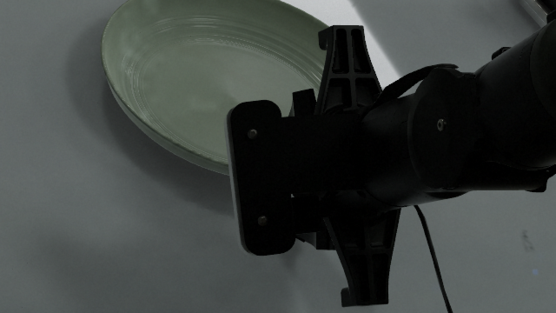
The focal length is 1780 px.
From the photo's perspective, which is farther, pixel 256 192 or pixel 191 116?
pixel 191 116

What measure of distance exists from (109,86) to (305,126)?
0.704 ft

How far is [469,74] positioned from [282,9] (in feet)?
1.339

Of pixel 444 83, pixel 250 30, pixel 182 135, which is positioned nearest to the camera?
pixel 444 83

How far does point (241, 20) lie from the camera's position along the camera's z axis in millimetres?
1223

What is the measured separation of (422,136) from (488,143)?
4.6 cm

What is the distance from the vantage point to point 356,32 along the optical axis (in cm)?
100.4

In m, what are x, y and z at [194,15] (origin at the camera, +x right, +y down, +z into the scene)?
(-0.057, -0.096, 1.211)

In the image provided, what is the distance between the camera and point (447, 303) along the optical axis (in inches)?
38.49

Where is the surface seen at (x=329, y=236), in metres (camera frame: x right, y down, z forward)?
(0.029, 0.045, 0.999)

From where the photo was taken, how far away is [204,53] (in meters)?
1.194

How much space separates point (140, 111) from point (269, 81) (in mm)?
108

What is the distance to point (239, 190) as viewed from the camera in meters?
0.929

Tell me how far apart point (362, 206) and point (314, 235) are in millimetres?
59

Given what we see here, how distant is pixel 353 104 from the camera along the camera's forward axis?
3.259ft

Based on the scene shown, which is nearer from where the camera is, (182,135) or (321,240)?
(321,240)

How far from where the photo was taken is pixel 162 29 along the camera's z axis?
119.4cm

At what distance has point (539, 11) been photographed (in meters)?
1.336

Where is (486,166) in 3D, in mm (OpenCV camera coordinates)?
(98, 5, 838)

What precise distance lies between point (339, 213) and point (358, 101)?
0.066 metres

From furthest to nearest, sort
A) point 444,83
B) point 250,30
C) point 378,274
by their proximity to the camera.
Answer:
1. point 250,30
2. point 378,274
3. point 444,83

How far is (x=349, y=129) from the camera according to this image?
0.941 meters

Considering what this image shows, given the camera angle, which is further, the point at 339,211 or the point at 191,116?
the point at 191,116
